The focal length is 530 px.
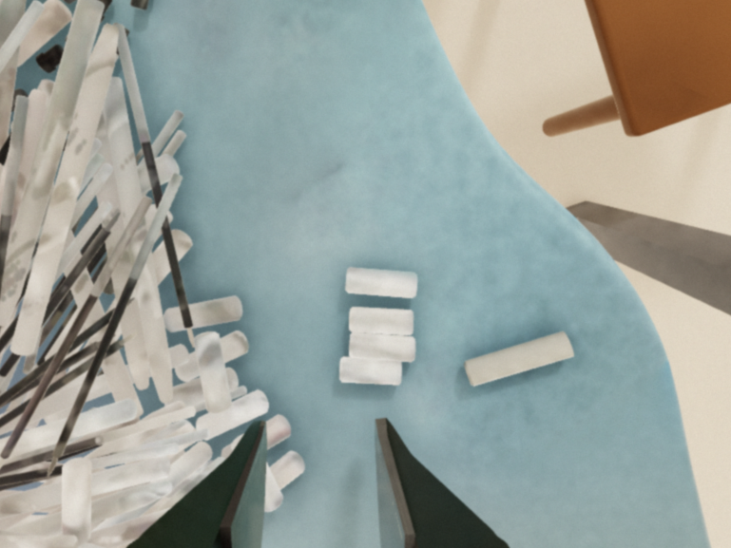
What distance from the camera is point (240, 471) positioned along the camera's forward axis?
0.541 feet

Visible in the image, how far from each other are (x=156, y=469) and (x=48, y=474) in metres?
0.041

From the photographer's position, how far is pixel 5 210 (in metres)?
0.182

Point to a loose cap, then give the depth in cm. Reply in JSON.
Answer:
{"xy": [363, 375], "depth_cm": 21.8}

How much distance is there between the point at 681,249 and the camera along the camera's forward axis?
0.471 meters

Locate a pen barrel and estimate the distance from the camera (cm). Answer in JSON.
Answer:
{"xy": [48, 272], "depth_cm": 19.0}

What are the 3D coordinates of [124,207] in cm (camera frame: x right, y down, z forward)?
(-9.3, -2.5, 19.5)

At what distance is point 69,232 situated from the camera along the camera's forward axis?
0.204m

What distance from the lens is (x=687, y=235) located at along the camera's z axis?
1.640 ft

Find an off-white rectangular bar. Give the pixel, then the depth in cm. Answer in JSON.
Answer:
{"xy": [563, 348], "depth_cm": 21.2}

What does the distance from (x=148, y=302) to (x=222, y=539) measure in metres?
0.097

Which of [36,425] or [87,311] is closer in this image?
[87,311]

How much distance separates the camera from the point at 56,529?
21.3 centimetres

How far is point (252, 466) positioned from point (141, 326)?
0.253 ft

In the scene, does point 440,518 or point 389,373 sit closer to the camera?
point 440,518

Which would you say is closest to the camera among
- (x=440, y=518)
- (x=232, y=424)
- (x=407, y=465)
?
(x=440, y=518)

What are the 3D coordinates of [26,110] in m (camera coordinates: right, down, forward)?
(-0.120, -0.057, 0.175)

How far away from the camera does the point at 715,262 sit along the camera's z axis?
1.379 feet

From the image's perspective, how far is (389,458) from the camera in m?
0.175

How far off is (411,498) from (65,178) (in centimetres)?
15.8
